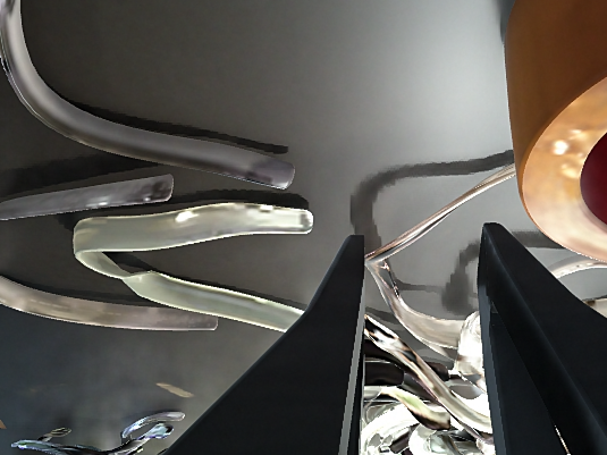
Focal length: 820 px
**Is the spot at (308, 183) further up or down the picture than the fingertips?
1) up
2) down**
1) up

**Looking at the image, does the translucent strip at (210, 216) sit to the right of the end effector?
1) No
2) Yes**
1) No

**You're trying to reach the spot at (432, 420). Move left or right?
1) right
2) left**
1) right

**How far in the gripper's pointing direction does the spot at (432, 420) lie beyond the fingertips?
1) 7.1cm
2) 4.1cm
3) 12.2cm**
3) 12.2cm

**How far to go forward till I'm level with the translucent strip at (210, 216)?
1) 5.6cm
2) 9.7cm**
2) 9.7cm

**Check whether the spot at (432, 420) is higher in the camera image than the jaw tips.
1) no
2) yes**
1) no

